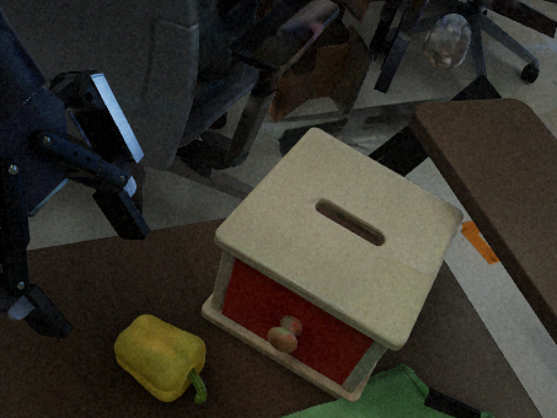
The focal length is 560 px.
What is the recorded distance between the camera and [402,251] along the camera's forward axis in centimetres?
40.9

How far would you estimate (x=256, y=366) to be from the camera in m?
0.448

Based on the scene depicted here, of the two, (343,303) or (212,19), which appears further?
(212,19)

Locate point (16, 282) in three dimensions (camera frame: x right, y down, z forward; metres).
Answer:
(-0.128, 0.037, 0.294)

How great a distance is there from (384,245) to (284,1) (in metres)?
0.661

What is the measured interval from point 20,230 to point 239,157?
0.725m

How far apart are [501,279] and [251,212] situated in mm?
1297

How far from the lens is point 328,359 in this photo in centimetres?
42.5

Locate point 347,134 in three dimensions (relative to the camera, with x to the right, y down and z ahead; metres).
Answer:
(0.221, -0.234, 1.764)

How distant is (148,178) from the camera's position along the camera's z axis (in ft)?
4.864

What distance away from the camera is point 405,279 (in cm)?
39.2

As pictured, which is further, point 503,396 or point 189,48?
point 189,48

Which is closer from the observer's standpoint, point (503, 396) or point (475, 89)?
point (503, 396)

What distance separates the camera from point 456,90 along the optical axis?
81.39 inches

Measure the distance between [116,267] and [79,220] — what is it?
3.072 ft

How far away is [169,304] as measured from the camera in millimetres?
469

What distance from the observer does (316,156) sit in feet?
1.491
